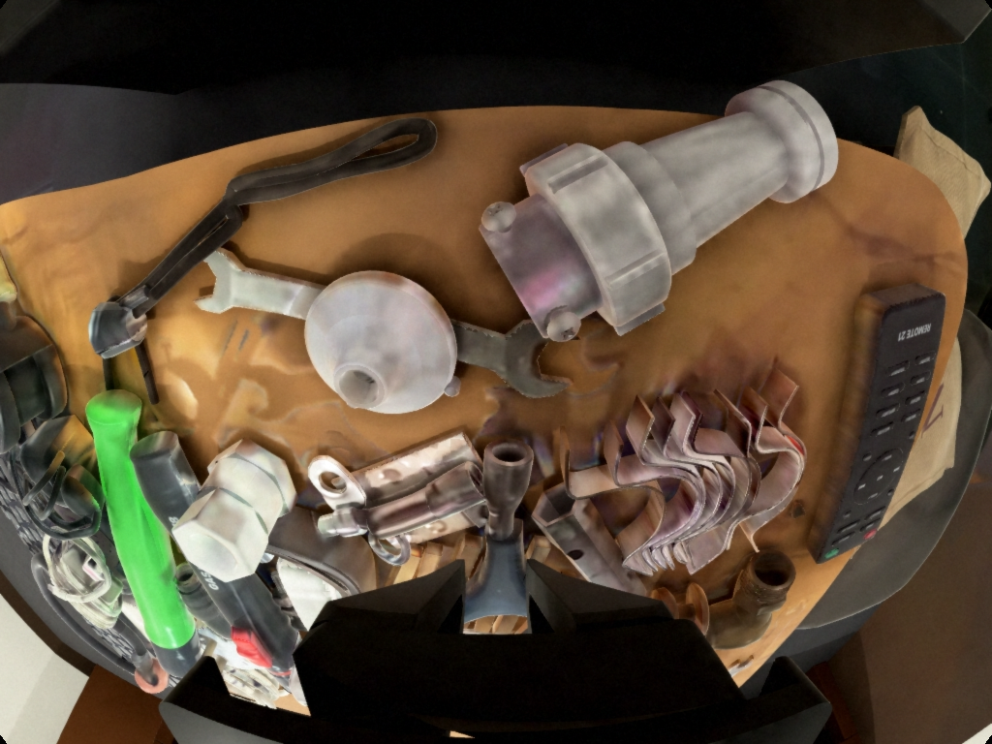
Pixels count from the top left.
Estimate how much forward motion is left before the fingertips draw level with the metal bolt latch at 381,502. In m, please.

0.007 m

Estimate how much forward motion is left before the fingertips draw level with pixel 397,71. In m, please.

0.159 m

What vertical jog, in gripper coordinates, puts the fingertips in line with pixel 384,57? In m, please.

0.314 m up

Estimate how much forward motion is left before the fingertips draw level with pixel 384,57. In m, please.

0.154 m

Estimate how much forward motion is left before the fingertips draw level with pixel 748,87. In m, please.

0.154 m

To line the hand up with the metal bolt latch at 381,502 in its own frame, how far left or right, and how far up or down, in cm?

4.1 cm to the left; 2.5 cm up

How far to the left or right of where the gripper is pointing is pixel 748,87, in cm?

22.3 cm to the right

